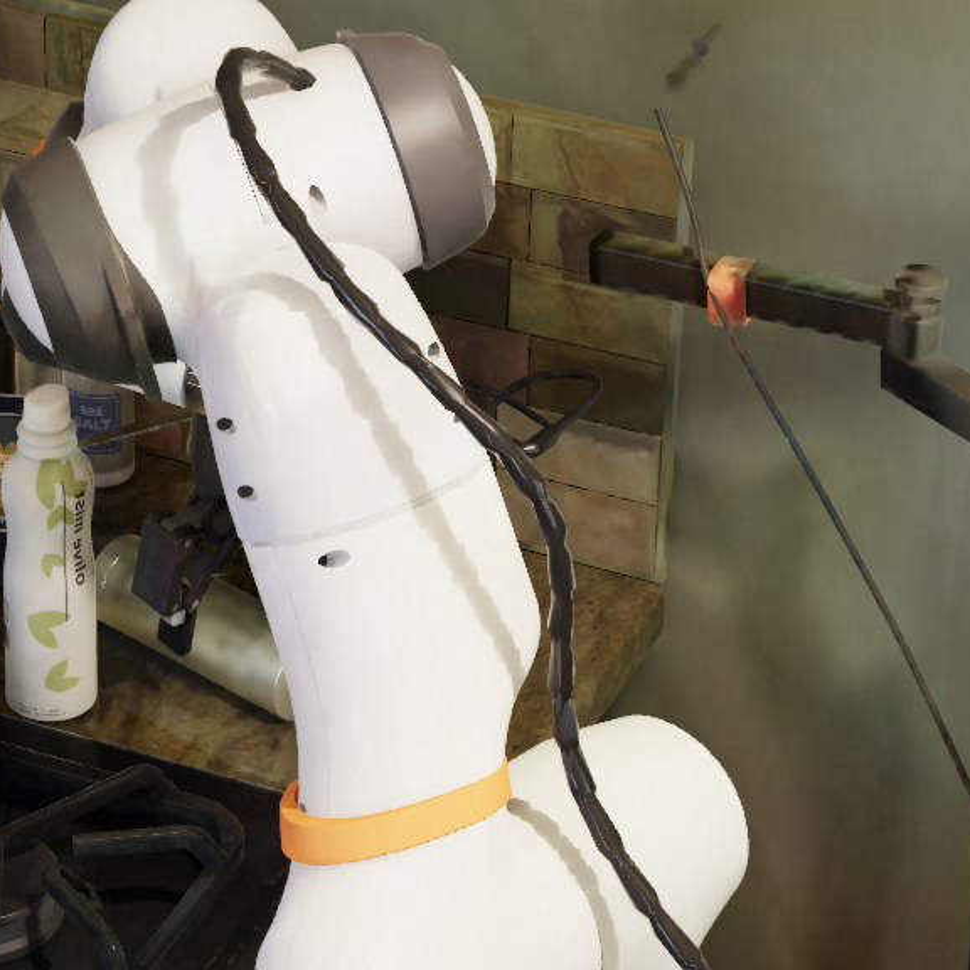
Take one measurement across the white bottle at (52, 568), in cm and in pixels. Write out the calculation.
Actual span ≈ 5.1 cm
Endpoints: (3, 570), (95, 568)
Span in the image = √((95 − 3)² + (570 − 568)²) = 92 px
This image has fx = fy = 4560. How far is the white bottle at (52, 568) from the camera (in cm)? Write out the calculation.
Depth = focal length × actual span / span in the image = 4560 × 5.1 / 92 = 252.8 cm
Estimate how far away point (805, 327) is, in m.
2.43
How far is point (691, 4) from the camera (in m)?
2.54
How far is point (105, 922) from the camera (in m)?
2.43
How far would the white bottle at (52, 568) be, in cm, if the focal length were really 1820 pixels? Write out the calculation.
Depth = focal length × actual span / span in the image = 1820 × 5.1 / 92 = 100.9 cm
